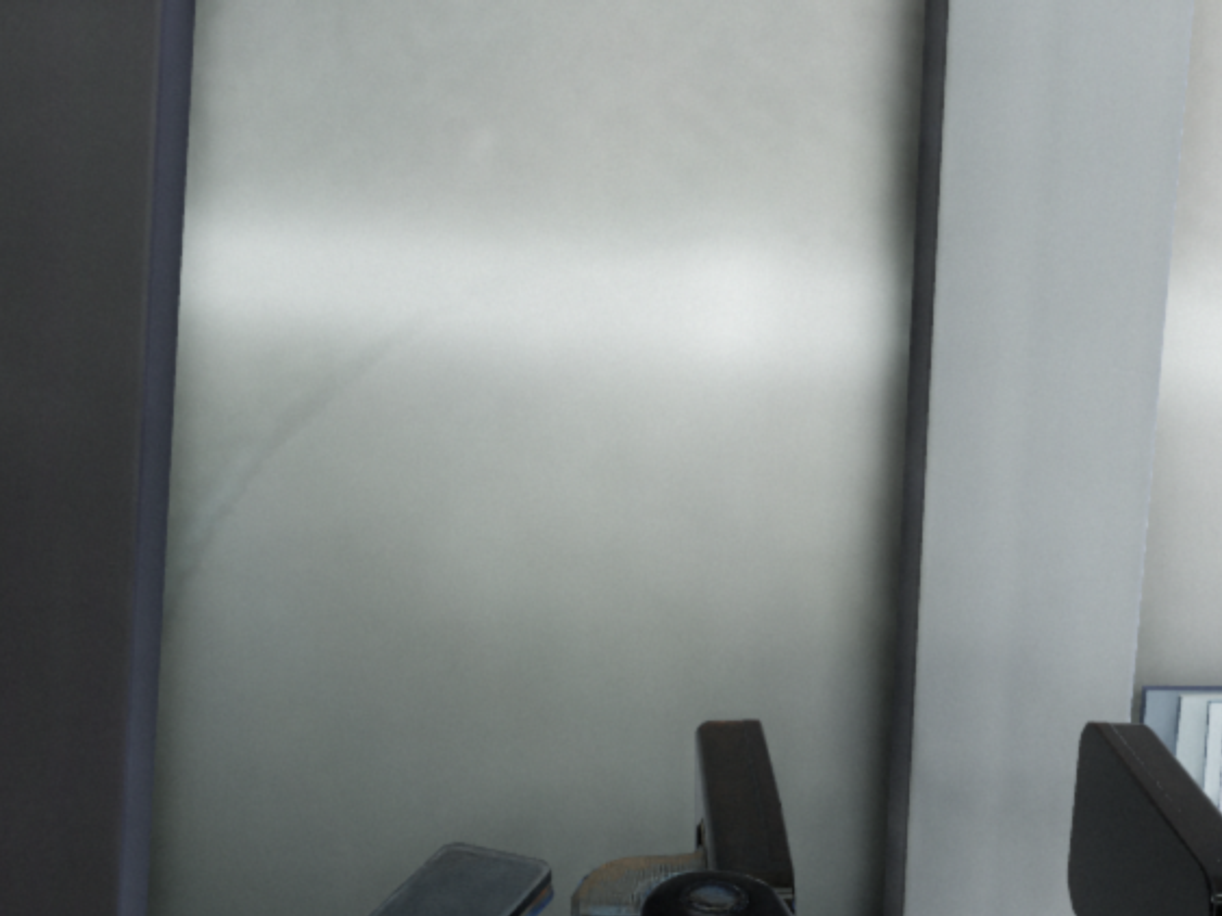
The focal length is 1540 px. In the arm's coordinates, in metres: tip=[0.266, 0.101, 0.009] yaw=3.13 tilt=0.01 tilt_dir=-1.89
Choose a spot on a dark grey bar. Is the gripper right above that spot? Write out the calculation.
Dark grey bar: at (44, 116)
Where the gripper would land: (863, 681)
Offset right in the image ~ -0.097 m
Offset up in the image ~ 0.072 m
Image right, in the arm's axes = (cos(yaw), sin(yaw)) = (cos(3.13), sin(3.13)) = (-1.000, 0.012)
Image up, in the arm's axes = (-sin(yaw), cos(yaw)) = (-0.012, -1.000)
Move = offset right * image right + offset up * image up = -0.097 * (-1.000, 0.012) + 0.072 * (-0.012, -1.000) = (0.096, -0.073) m
Target = tip + move = (0.266, 0.101) + (0.096, -0.073) = (0.362, 0.028) m
Length of the move = sqrt(0.096**2 + (-0.073)**2) = 0.121 m
Lined up (within 0.02 m)? 0.121 >= 0.02, so no
